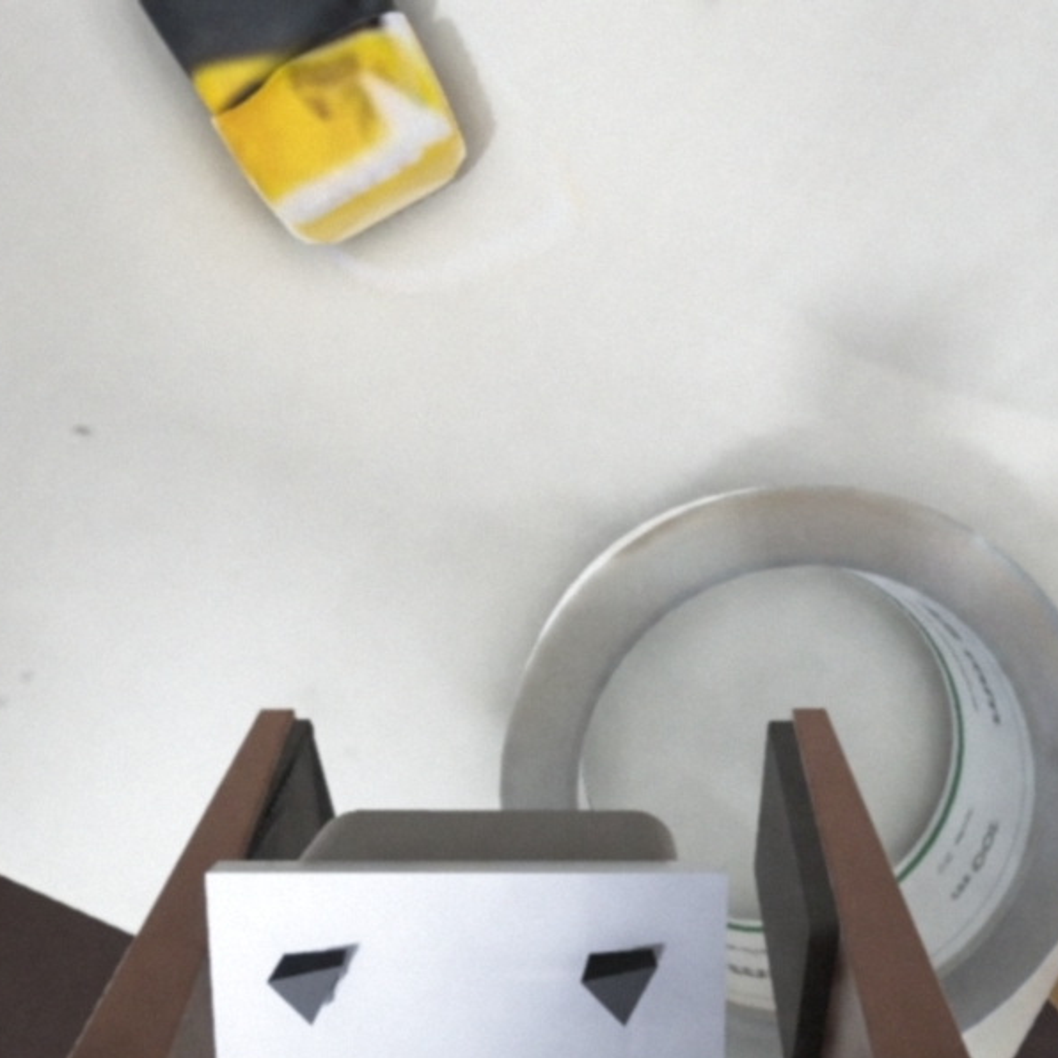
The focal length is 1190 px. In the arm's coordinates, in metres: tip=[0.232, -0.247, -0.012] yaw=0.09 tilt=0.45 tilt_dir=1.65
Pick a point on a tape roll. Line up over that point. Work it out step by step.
Tape roll: at (1039, 682)
Where the gripper would land: (557, 730)
Gap right in the image ≈ 0.081 m
Gap up in the image ≈ 0.008 m
Image right, in the arm's axes = (cos(yaw), sin(yaw)) = (cos(0.09), sin(0.09)) = (0.996, 0.090)
Image up, in the arm's axes = (-sin(yaw), cos(yaw)) = (-0.090, 0.996)
Move = gap right · image right + gap up · image up = 0.081 · (0.996, 0.090) + 0.008 · (-0.090, 0.996) = (0.080, 0.015) m
New position = tip + move = (0.232, -0.247) + (0.080, 0.015) = (0.312, -0.232) m
Distance to move = √(0.080² + 0.015²) = 0.081 m
Lined up before the move (within 0.02 m)? 0.081 ≥ 0.02, so no
